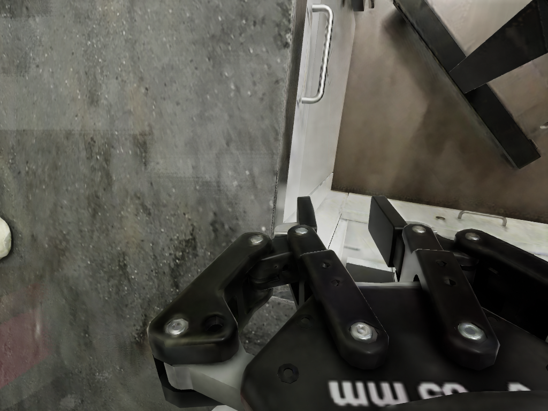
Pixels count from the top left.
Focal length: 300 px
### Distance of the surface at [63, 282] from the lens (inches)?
15.5

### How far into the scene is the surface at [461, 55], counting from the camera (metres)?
0.845

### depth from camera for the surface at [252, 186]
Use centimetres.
28.5

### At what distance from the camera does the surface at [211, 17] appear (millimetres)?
262

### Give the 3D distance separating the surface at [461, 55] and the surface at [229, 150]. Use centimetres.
87.2

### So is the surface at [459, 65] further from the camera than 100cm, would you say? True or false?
false

